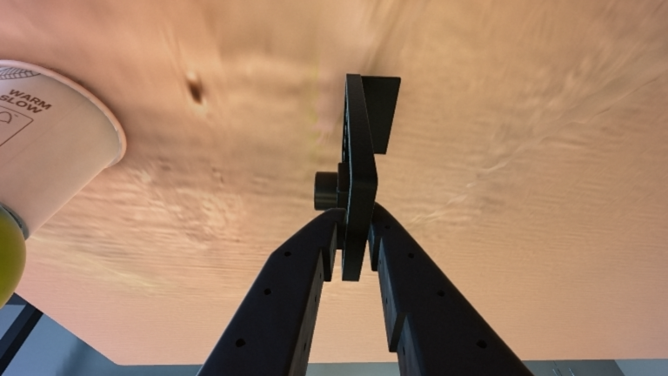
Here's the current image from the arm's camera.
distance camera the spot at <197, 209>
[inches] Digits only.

7.6

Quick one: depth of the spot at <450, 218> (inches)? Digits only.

8.6

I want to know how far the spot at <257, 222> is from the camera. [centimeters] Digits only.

20.8

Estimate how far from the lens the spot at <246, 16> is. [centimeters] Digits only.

11.2

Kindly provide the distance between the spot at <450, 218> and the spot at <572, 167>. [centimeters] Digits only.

8.7

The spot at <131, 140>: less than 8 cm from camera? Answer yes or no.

No.

